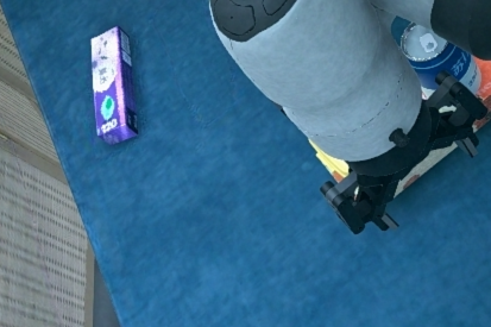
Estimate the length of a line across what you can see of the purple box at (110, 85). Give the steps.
Physical size ≈ 6.2 cm
Endpoints: (93, 87), (132, 84)
Size in pixels = √((132 − 93)² + (87 − 84)²) = 39 px
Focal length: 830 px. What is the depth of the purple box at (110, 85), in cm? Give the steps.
Depth = focal length × physical size ÷ size in pixels = 830 × 6.2 ÷ 39 = 131.9 cm
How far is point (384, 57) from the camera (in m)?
0.537
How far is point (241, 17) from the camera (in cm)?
47.5
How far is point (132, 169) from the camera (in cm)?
124.4
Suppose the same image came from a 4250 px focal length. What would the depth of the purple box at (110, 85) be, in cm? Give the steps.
Depth = focal length × physical size ÷ size in pixels = 4250 × 6.2 ÷ 39 = 675.6 cm
